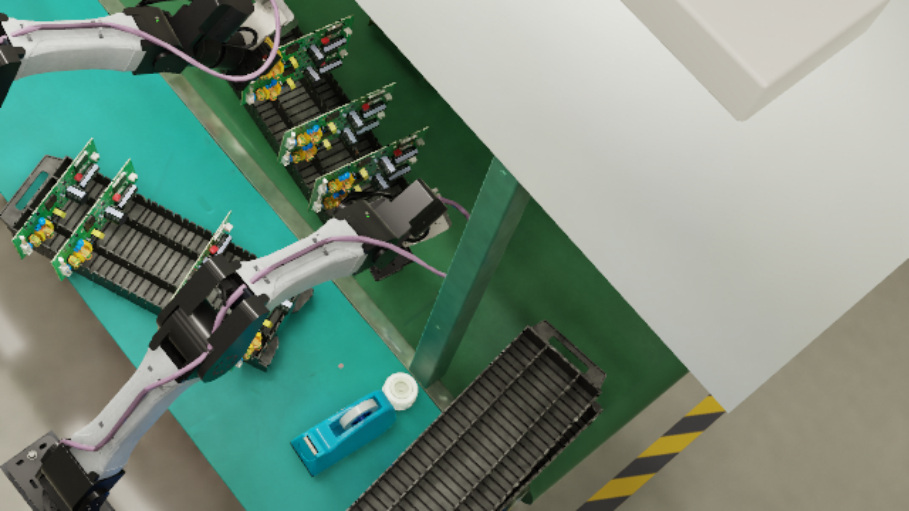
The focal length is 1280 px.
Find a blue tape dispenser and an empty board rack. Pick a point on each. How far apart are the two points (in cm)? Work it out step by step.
Blue tape dispenser: pixel (350, 439), depth ≈ 173.9 cm
Empty board rack: pixel (493, 418), depth ≈ 175.3 cm
Difference in the image plane ≈ 19.8 cm
Depth difference = 175.3 - 173.9 = 1.4 cm
Total distance = √(difference in the image plane² + depth difference²) = √(19.8² + 1.4²) = 19.8 cm
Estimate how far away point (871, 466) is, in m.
2.683
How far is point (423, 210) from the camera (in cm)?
164.3
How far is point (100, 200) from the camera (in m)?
1.792
